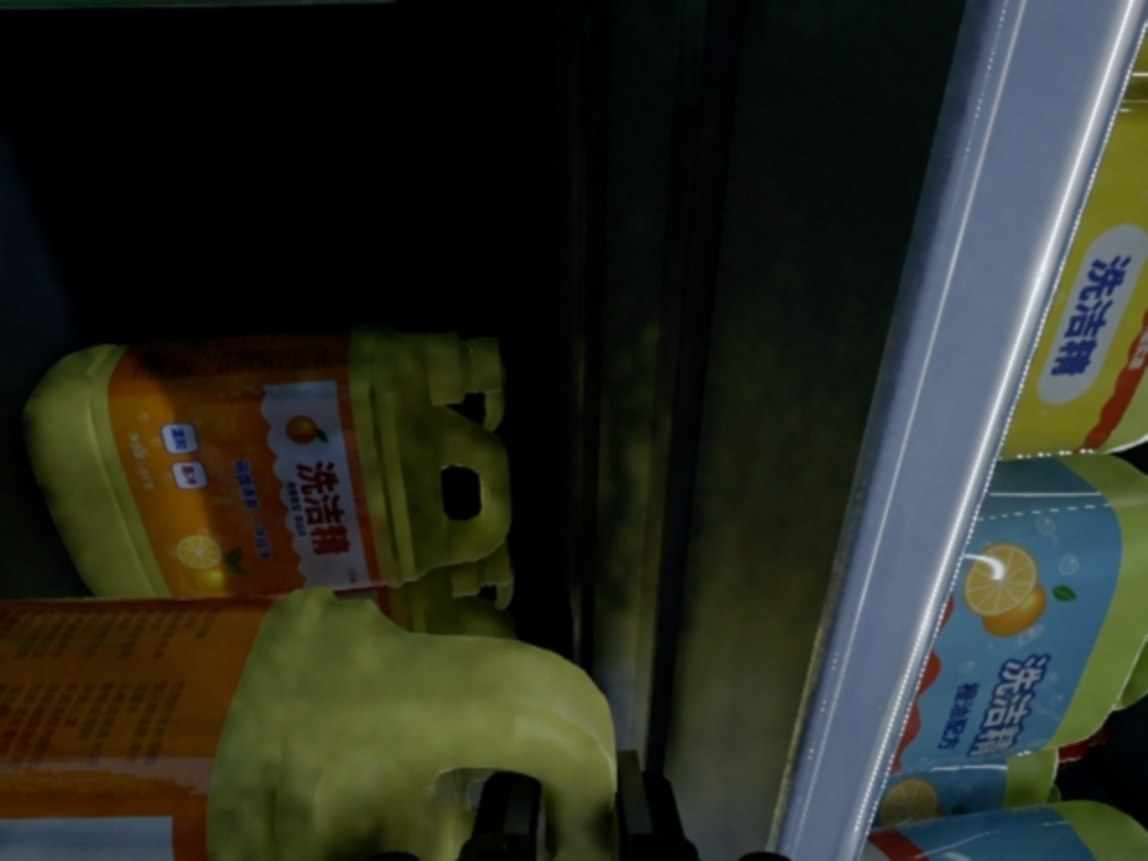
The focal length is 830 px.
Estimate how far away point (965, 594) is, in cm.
30.8
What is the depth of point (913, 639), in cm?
16.2
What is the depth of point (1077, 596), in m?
0.318
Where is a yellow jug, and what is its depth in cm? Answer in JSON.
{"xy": [208, 492], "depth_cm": 39.6}
